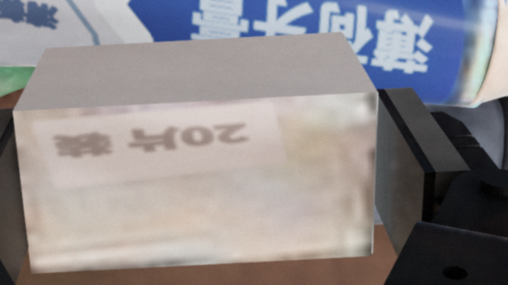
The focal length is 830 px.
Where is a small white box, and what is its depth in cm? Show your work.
Position in the image: (266, 174)
Edges: (18, 161), (377, 142)
Size in the image = sqrt((377 - 18)^2 + (161 - 142)^2) = 360 px
Physical size ≈ 6.1 cm
Distance = focal length * physical size / size in the image = 830 * 6.1 / 360 = 14.1 cm
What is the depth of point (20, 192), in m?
0.144
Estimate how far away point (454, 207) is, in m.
0.107
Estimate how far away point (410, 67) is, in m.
0.211
